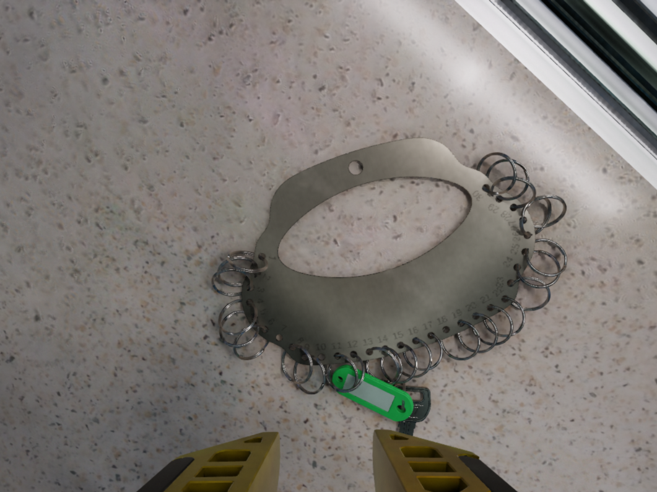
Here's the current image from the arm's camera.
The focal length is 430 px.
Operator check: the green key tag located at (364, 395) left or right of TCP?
right
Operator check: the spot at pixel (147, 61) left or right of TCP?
left
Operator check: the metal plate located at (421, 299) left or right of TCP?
right
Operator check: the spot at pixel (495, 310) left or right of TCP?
right
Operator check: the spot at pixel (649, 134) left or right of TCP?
right
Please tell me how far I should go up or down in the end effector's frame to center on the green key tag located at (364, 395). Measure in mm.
down by 42 mm
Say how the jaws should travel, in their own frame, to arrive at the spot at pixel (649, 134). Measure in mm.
right by 196 mm, up by 108 mm, forward by 140 mm
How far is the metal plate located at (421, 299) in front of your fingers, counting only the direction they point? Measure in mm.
102 mm
